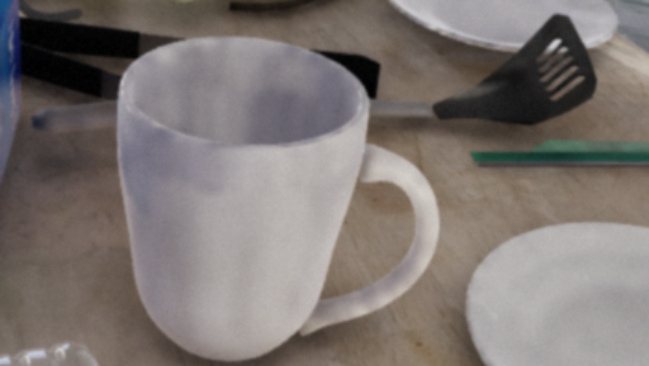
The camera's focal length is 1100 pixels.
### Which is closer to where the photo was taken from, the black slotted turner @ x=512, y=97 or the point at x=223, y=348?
It looks like the point at x=223, y=348 is nearer.

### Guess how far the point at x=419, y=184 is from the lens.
About 16.8 inches.

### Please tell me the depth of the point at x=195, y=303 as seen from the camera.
Roughly 16.6 inches from the viewpoint.

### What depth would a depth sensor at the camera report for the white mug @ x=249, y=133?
Its depth is about 18.8 inches.

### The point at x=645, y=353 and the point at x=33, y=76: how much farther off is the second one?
My estimate is 6.1 inches.

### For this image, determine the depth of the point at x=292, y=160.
The point at x=292, y=160 sits about 15.2 inches away.

